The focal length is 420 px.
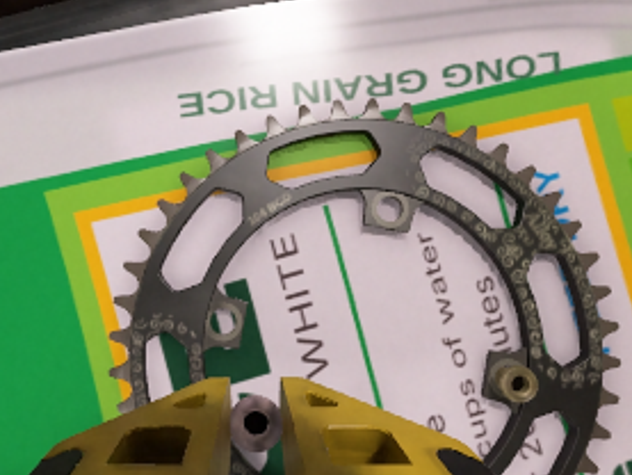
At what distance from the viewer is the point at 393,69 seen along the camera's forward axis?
15.8 centimetres

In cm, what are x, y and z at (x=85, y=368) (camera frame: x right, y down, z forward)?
(-7.9, 4.5, 12.8)

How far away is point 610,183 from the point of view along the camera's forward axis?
174mm

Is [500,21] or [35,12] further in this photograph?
[500,21]

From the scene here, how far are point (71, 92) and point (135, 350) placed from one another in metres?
0.091

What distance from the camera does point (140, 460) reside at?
0.067 metres

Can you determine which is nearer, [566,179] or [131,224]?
[131,224]

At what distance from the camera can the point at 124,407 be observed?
5.10 inches

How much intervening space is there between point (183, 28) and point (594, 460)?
205 millimetres

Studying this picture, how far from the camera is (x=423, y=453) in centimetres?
6.4

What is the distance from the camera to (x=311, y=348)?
147mm

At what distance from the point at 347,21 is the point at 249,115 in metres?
0.048

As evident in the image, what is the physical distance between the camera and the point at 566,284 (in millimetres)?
167

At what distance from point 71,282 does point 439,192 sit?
0.131 meters

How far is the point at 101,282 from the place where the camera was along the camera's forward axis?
0.133 m

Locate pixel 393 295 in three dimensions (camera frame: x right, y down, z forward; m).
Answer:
(0.025, 0.021, 0.155)

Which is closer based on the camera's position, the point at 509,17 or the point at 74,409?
the point at 74,409
